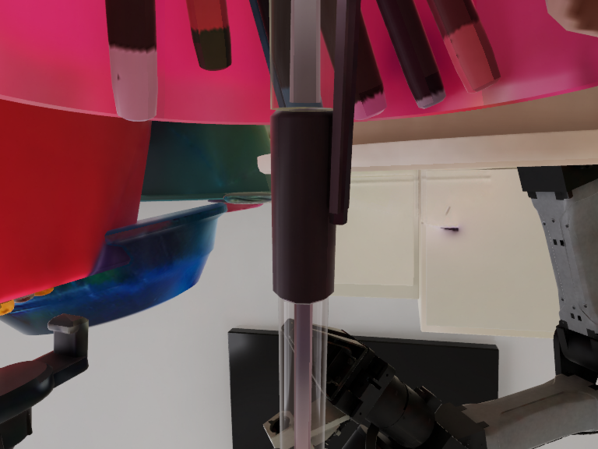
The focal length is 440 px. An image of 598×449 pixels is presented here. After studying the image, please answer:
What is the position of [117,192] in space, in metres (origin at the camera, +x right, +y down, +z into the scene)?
(-0.272, -0.047, 0.651)

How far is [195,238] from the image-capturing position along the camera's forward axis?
742 millimetres

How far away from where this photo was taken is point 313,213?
6.6cm

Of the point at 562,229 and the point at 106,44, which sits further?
the point at 562,229

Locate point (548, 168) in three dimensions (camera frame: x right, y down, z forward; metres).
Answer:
(0.290, -0.065, 0.506)

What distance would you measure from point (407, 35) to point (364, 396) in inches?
15.05

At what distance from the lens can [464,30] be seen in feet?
0.309

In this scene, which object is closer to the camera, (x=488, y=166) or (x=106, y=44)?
(x=106, y=44)

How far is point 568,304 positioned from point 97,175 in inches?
25.71

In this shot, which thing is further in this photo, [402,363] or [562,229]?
[402,363]

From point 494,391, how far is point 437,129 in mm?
1919

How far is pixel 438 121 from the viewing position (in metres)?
0.190

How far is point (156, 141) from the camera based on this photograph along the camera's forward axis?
0.876 m

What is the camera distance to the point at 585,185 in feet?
1.650

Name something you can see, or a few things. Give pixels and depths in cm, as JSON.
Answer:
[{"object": "black phone holder", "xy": [27, 389], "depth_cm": 17.9}, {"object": "dark maroon rod", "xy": [478, 73], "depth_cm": 9.6}, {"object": "red-brown rod", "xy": [215, 23], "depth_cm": 10.3}, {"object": "clear black pen", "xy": [311, 42], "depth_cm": 5.9}, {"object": "black rod", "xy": [400, 30], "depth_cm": 10.3}, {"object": "dark brown rod", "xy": [132, 48], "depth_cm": 9.1}]

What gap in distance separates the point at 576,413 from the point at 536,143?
0.522m

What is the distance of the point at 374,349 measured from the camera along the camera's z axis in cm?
190.9

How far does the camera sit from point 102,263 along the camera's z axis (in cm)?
59.0
